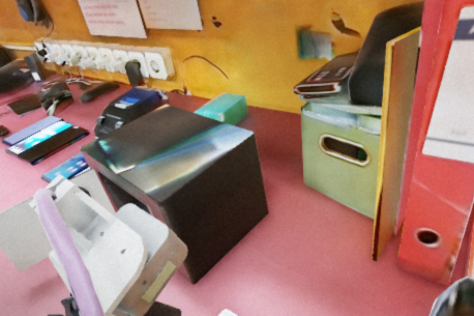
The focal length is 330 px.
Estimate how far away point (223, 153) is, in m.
0.426
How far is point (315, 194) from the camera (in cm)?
56.1
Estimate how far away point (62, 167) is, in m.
0.746
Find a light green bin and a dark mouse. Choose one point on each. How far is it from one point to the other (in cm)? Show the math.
Light green bin: at (334, 182), depth ≈ 52.4 cm
Dark mouse: at (101, 92), depth ≈ 111.3 cm
Gap across the image ≈ 67.6 cm
Depth gap = 111.3 - 52.4 = 58.9 cm
Straight-line distance = sqrt(gap across the image^2 + depth gap^2) = sqrt(67.6^2 + 58.9^2) = 89.7 cm
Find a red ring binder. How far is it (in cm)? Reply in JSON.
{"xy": [451, 146], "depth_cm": 32.2}
